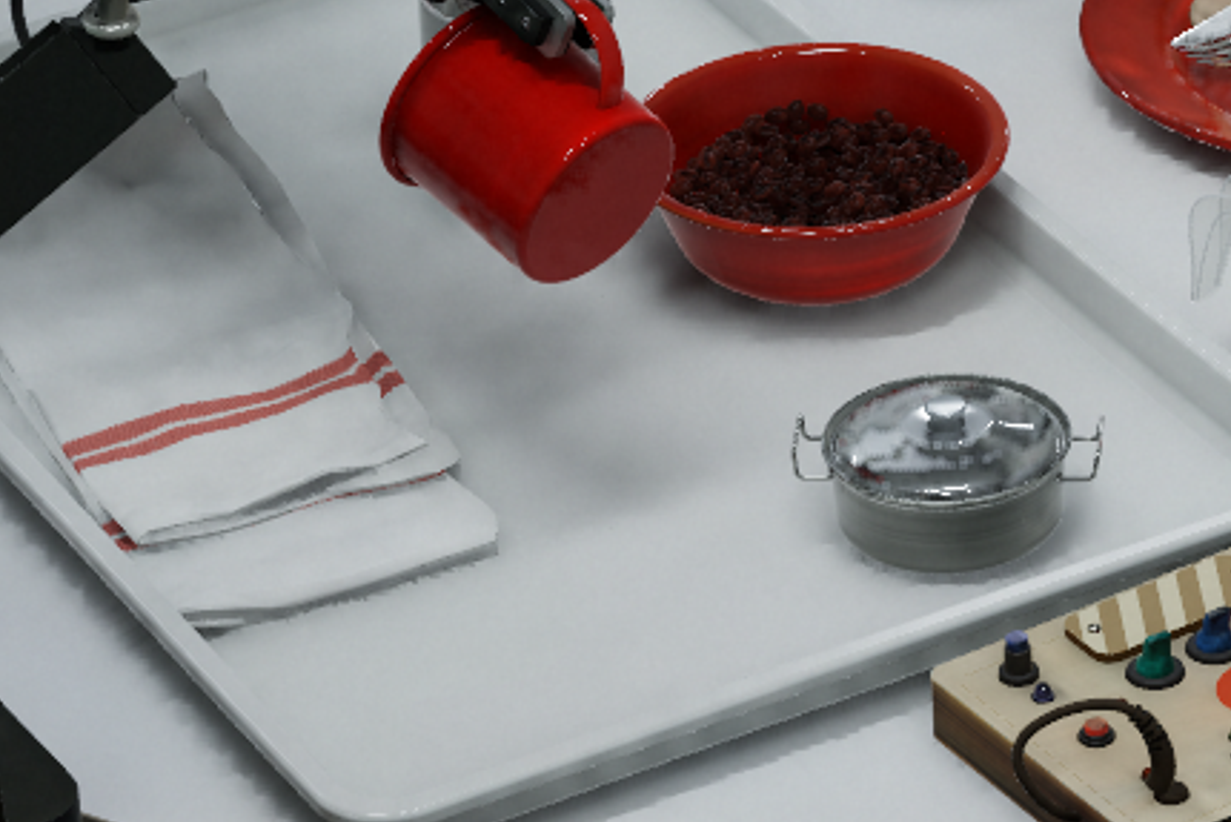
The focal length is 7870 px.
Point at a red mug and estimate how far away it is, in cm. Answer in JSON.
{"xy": [565, 196], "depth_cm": 304.0}
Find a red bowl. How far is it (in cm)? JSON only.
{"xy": [843, 73], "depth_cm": 333.7}
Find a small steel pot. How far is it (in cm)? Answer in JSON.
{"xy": [868, 525], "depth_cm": 307.8}
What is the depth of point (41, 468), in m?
3.130
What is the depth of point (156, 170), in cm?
331.3
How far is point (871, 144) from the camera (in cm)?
332.5
